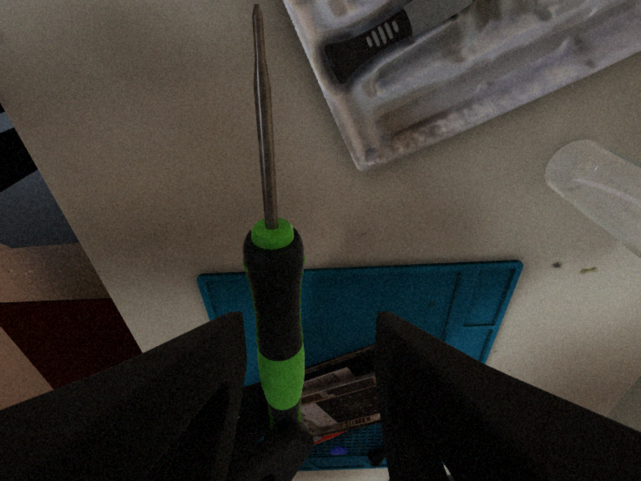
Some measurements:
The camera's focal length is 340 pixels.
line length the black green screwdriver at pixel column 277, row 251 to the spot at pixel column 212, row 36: 0.139 meters
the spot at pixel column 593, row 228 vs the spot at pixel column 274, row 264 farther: the spot at pixel column 593, row 228
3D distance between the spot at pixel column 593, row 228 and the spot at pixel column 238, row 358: 0.254 meters
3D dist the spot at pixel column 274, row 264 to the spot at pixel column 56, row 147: 0.189 meters
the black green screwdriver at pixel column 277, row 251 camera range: 0.068 meters
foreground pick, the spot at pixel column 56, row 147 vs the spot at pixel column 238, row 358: the spot at pixel column 238, row 358
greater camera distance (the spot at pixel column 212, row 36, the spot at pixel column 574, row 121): the spot at pixel column 574, row 121
